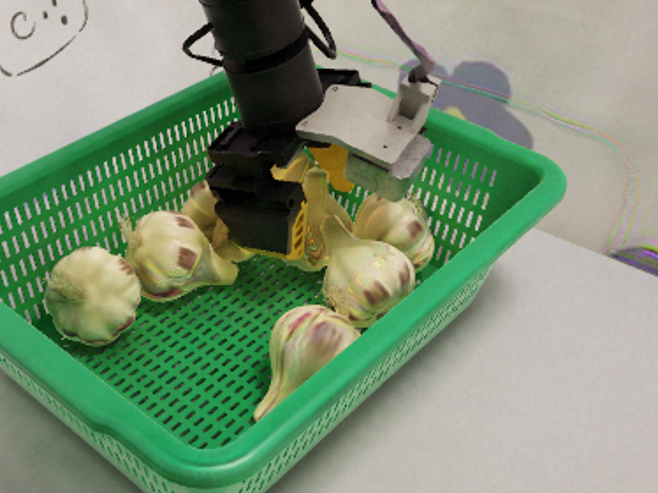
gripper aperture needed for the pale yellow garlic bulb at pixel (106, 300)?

6.0 cm

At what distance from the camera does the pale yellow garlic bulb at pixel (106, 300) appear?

54.9 cm

